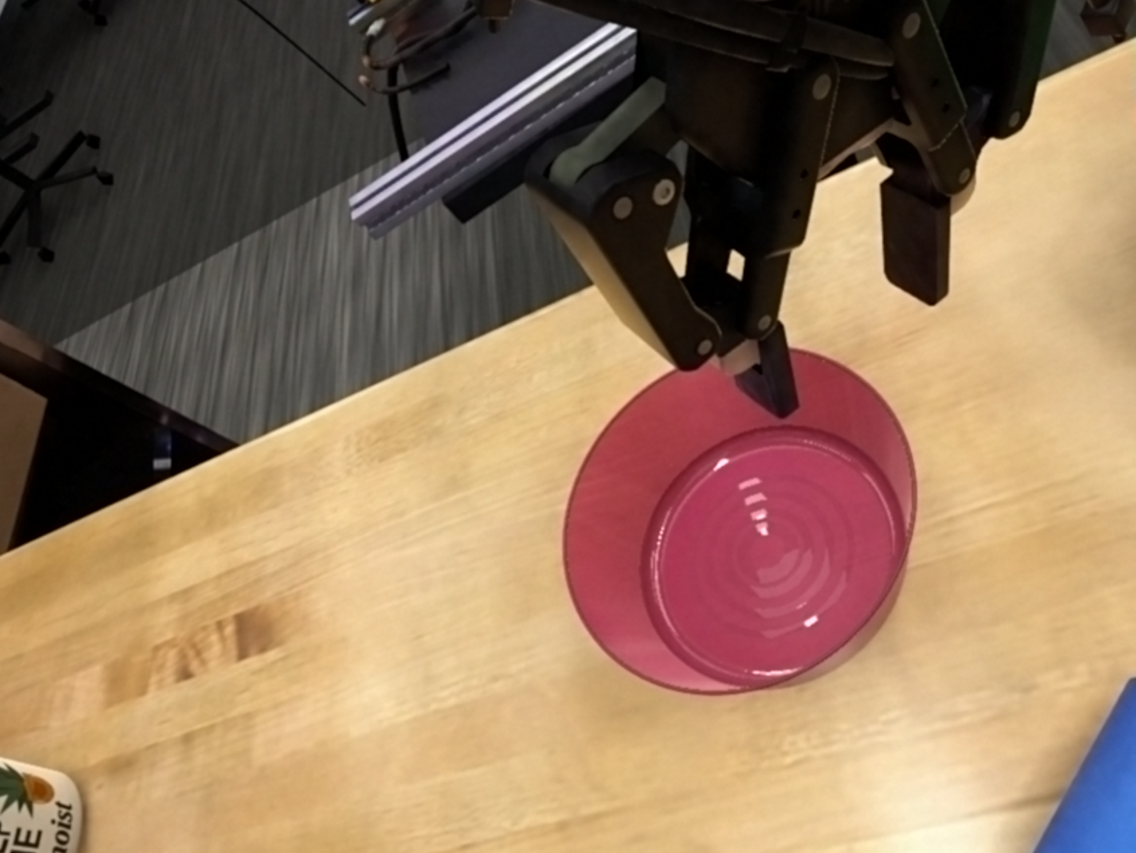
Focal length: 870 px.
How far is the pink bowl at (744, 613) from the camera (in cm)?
28.9
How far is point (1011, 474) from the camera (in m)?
0.289
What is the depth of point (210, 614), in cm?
43.9
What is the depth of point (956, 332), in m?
0.320
